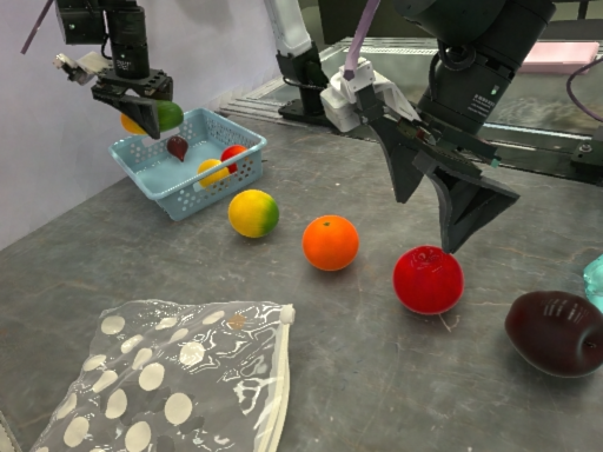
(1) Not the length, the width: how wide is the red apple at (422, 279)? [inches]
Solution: 3.0
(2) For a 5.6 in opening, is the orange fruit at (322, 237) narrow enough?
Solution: Yes
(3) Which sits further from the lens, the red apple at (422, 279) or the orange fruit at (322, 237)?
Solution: orange fruit
